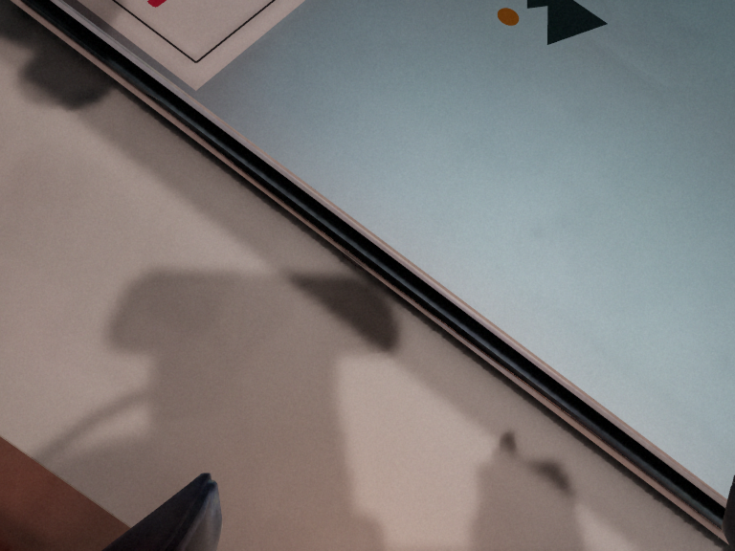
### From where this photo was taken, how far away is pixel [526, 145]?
About 18.6 cm.

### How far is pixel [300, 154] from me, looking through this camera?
Around 17.3 cm.

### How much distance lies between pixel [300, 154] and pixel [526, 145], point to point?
It's about 7.2 cm.

